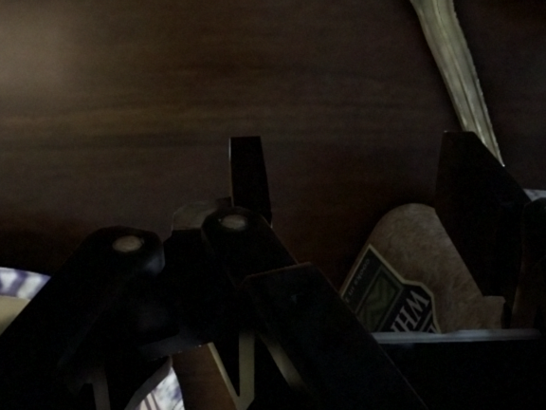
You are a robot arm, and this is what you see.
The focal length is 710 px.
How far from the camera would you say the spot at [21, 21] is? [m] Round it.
Approximately 0.26m.
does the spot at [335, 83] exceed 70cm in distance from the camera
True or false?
False.
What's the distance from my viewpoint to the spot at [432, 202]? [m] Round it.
0.32m.
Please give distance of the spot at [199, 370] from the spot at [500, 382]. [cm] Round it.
About 24cm.
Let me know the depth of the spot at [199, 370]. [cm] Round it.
32cm.
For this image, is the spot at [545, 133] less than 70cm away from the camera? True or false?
True.
